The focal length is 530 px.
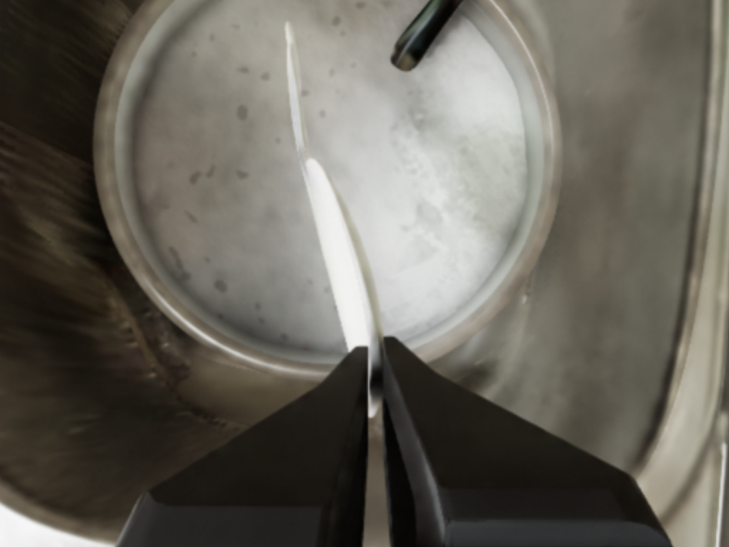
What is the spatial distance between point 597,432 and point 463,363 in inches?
6.13

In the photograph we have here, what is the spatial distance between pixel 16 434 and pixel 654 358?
0.29 meters

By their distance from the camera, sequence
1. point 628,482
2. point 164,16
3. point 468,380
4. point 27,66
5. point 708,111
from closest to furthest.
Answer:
point 628,482 → point 708,111 → point 27,66 → point 164,16 → point 468,380

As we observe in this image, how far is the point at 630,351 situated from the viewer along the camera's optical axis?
259 millimetres

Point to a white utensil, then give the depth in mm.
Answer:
(353,282), 149 mm

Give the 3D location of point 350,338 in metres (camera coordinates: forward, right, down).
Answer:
(0.163, -0.004, 0.020)

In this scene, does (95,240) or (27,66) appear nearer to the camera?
(27,66)

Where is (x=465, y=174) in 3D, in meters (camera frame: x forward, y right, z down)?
(0.328, 0.063, -0.062)

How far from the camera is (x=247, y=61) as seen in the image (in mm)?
317

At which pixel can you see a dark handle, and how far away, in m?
(435, 14), 0.309 m

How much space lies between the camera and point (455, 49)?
0.33 meters

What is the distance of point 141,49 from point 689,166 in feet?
0.97

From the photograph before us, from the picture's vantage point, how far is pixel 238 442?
0.209 ft

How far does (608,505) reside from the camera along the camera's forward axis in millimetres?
45

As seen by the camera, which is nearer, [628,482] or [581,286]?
[628,482]

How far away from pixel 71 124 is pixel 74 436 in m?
0.18

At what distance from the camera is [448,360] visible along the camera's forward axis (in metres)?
0.41

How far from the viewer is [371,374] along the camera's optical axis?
11.3 cm

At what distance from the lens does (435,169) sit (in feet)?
1.07
